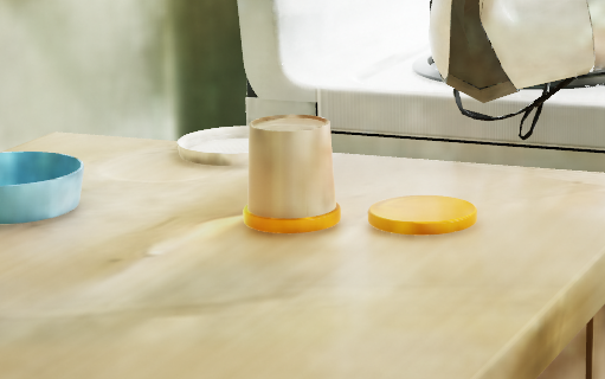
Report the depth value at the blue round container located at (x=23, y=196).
The blue round container located at (x=23, y=196) sits about 117 centimeters away.

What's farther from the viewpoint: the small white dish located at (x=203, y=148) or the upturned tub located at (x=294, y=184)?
That's the small white dish.

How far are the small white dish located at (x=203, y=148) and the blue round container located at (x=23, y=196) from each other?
The distance is about 24 centimeters.

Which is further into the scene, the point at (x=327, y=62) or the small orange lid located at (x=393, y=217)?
The point at (x=327, y=62) is farther.

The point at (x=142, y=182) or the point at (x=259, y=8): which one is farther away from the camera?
The point at (x=259, y=8) is deeper.

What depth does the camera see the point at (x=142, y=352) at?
Somewhere near 92 centimeters.

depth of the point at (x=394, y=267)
Around 106 centimeters.

